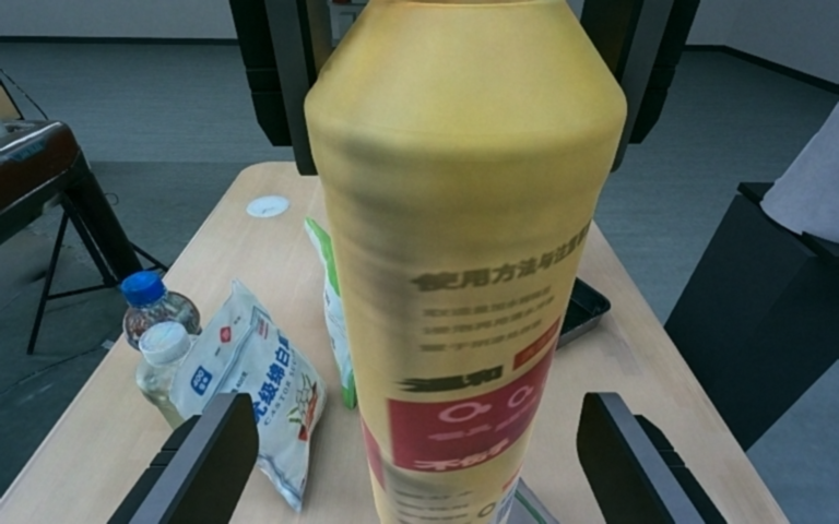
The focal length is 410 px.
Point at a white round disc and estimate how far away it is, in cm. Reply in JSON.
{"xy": [282, 204], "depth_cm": 77.1}
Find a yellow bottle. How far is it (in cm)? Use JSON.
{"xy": [427, 230], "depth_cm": 6.7}
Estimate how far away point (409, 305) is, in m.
0.08
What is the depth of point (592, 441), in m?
0.10
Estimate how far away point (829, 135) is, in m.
0.45
